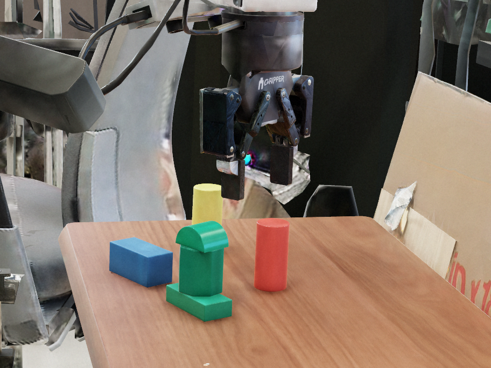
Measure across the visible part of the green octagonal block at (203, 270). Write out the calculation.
Real size ≈ 3.7 cm
Edges: (178, 270), (222, 271)
Size in the image = √((222 - 178)² + (271 - 270)²) = 44 px
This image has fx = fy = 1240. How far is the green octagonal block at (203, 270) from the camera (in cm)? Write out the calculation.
Depth = focal length · real size / size in the image = 1240 · 3.7 / 44 = 104.3 cm
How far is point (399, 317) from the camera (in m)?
1.066
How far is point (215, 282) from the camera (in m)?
1.050
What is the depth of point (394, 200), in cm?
136.9
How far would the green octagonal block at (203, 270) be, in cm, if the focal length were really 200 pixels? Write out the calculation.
Depth = focal length · real size / size in the image = 200 · 3.7 / 44 = 16.8 cm
